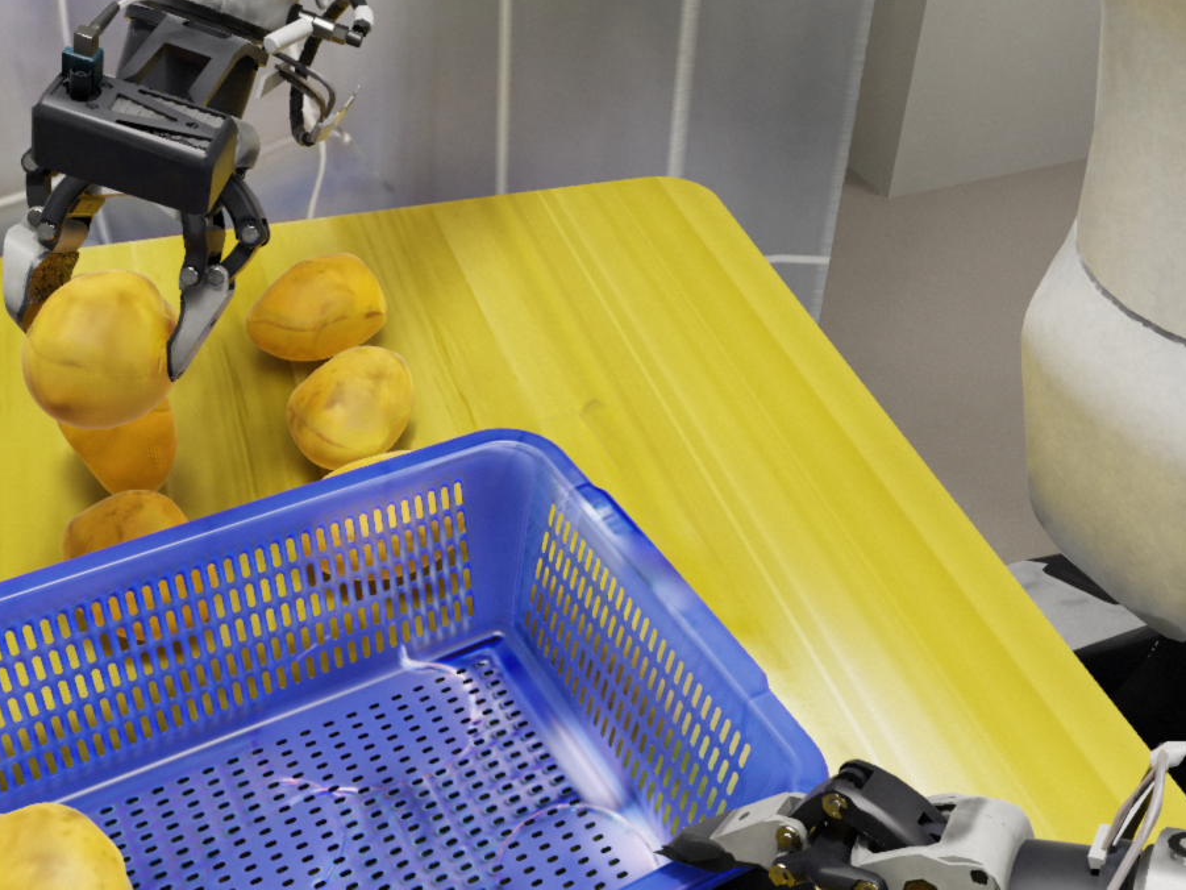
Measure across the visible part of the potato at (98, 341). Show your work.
Actual span ~ 7.1 cm
Edge pixels: (98, 271), (98, 428)
Span in pixels = 428 - 271 = 157 px
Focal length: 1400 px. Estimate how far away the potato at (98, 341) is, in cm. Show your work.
Depth = focal length * actual span / span in pixels = 1400 * 7.1 / 157 = 63.3 cm
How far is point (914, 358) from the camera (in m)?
2.237
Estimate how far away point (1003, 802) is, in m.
0.444
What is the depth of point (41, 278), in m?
0.613
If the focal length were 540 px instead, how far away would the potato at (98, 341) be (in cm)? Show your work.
Depth = focal length * actual span / span in pixels = 540 * 7.1 / 157 = 24.4 cm
